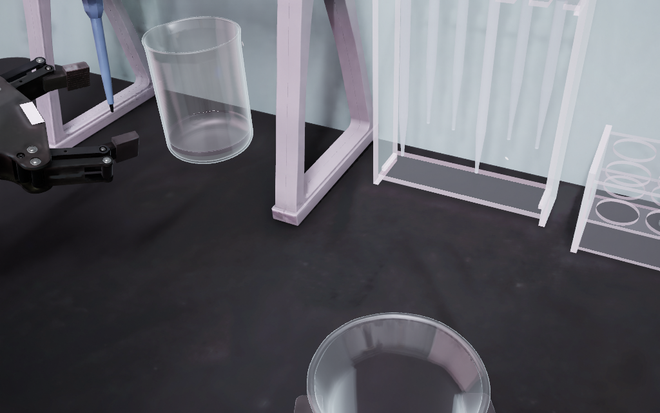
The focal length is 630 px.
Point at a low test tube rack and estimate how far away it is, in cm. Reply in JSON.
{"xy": [615, 234], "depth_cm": 49.6}
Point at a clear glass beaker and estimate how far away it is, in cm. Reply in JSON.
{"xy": [207, 126], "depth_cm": 58.7}
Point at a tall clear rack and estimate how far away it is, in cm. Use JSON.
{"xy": [419, 169], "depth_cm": 57.4}
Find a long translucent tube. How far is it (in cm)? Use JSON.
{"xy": [403, 86], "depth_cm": 52.7}
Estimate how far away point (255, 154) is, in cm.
63.0
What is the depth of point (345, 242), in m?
0.51
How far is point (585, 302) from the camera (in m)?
0.45
